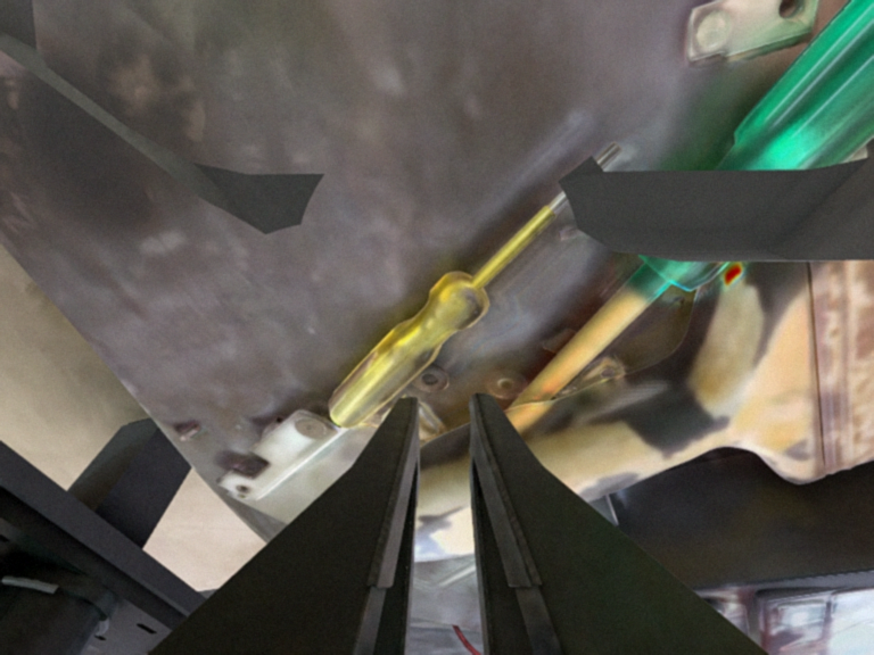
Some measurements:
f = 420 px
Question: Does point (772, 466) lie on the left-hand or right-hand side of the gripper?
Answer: right

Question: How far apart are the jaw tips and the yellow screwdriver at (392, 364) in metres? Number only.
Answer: 0.033

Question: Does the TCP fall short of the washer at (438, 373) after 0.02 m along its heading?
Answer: yep

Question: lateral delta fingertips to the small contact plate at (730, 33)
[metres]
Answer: right by 0.064

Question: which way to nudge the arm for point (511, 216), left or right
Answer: right

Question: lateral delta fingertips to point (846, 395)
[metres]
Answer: right by 0.114

